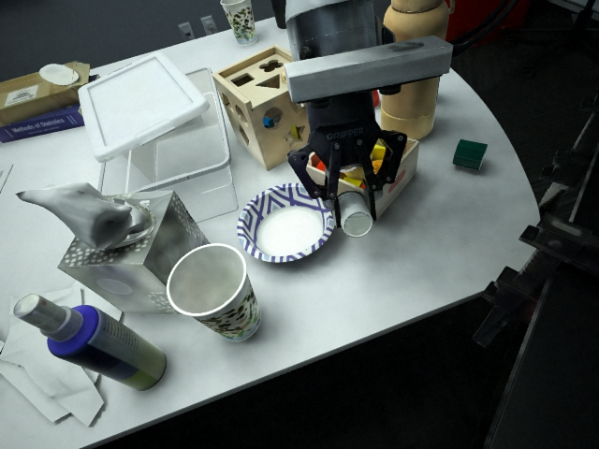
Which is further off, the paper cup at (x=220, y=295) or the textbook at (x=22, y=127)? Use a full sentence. Comparing how far the paper cup at (x=220, y=295) and the textbook at (x=22, y=127) are from the camera, the farther is the textbook.
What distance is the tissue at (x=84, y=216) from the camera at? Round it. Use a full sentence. The tissue at (x=84, y=216) lies at roughly 33 cm from the camera.
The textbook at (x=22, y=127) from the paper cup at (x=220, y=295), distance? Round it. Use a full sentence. The textbook at (x=22, y=127) and the paper cup at (x=220, y=295) sit about 79 cm from each other.
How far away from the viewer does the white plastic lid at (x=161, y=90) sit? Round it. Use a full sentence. From where the picture was taken, the white plastic lid at (x=161, y=90) is about 63 cm away.
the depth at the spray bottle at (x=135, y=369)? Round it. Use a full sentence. The distance between the lens and the spray bottle at (x=135, y=369) is 37 cm.
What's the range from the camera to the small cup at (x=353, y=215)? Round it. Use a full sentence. From the look of it, the small cup at (x=353, y=215) is 39 cm from the camera.
